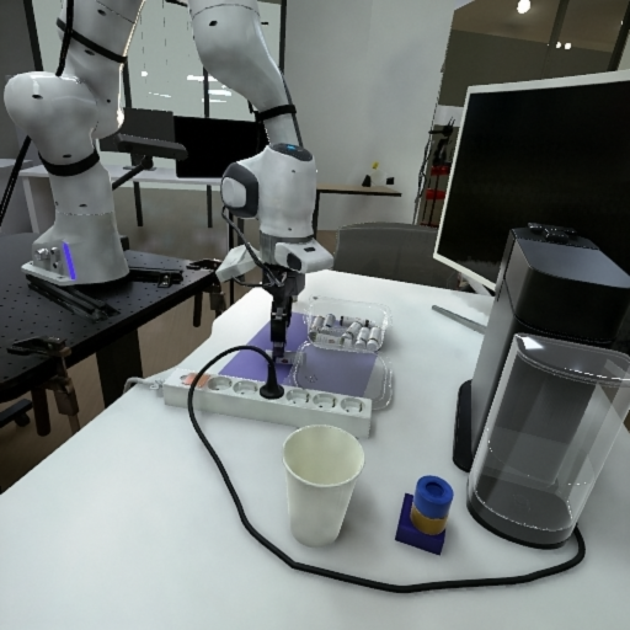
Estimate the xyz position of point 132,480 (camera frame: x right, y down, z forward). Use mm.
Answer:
(-228, 207, 520)

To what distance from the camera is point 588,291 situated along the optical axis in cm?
42.7

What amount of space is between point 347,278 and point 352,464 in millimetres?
840

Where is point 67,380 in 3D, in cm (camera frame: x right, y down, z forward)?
(-40.9, 10.8, 68.6)

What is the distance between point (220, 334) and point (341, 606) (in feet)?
1.906

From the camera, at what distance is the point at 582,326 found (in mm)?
442

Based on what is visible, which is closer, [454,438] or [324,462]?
[324,462]

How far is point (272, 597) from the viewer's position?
1.329 ft

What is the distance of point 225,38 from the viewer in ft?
2.046

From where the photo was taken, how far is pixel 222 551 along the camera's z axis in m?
0.444

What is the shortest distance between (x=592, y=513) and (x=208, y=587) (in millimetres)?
470

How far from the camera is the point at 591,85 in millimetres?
697

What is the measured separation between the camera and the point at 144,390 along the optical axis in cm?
68.6

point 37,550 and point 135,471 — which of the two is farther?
point 135,471

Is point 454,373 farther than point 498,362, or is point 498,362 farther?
point 454,373

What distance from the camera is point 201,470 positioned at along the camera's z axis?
1.778ft

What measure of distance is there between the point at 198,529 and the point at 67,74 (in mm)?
838
